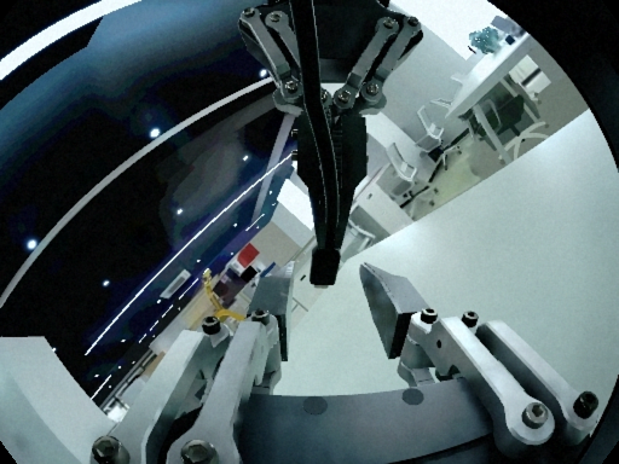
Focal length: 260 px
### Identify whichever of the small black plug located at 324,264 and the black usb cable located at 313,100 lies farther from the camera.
small black plug

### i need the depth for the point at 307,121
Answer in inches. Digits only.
4.1

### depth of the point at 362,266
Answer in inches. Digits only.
5.1

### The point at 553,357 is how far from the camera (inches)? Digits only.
3.9

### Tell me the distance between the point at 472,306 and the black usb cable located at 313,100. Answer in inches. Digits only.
9.8

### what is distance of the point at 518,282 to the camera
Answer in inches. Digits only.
7.0

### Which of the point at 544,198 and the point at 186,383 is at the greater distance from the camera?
point at 544,198

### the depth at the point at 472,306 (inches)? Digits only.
8.5

